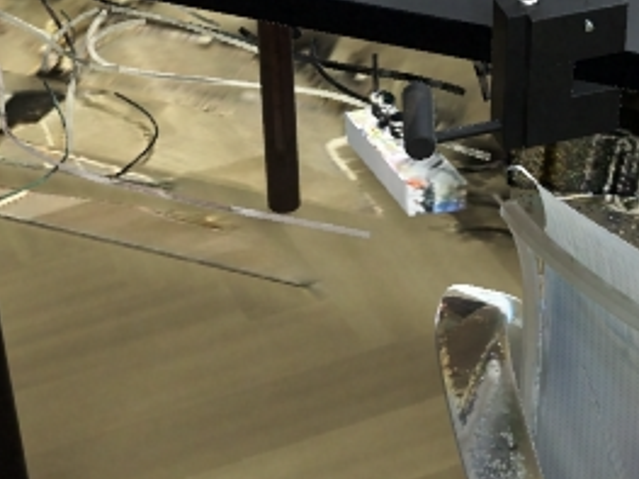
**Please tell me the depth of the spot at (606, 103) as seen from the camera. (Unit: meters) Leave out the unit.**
1.27

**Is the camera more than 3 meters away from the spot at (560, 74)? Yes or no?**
No

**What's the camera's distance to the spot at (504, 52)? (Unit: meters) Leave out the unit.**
1.24

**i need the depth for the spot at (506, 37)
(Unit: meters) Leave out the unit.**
1.23

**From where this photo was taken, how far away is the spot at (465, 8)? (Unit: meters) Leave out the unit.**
1.30

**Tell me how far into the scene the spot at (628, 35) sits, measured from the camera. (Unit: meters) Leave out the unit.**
1.26

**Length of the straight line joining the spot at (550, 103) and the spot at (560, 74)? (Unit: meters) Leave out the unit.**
0.02

